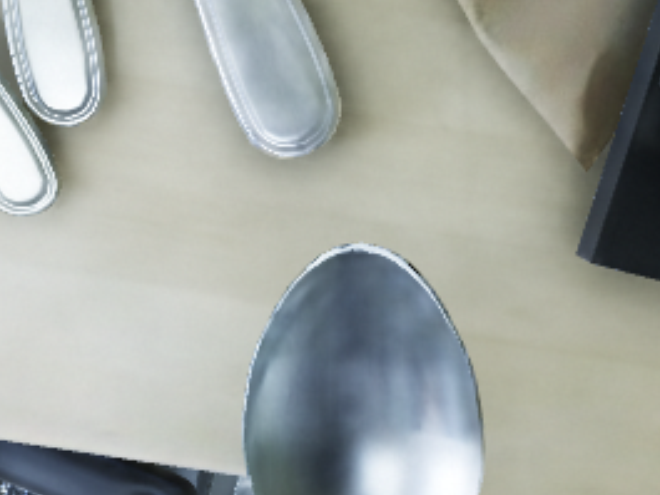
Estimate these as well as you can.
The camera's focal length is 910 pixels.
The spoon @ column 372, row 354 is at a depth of 13.3 cm.
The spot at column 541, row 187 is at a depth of 21.2 cm.
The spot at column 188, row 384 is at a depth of 22.1 cm.
